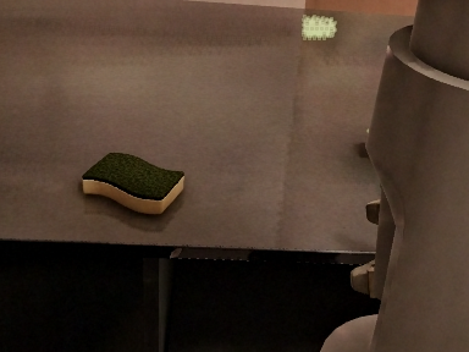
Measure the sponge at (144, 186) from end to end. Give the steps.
Actual size ≈ 11.4 cm
Opposite edges: (89, 168), (175, 196)
Size in pixels = √((175 - 89)² + (196 - 168)²) = 90 px
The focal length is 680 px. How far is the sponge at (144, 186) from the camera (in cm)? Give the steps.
Distance = focal length · actual size / size in pixels = 680 · 11.4 / 90 = 86.1 cm
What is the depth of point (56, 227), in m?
0.793
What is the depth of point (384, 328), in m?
0.424
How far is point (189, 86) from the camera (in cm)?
114.8
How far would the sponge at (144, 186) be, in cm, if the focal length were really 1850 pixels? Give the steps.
Distance = focal length · actual size / size in pixels = 1850 · 11.4 / 90 = 234.3 cm
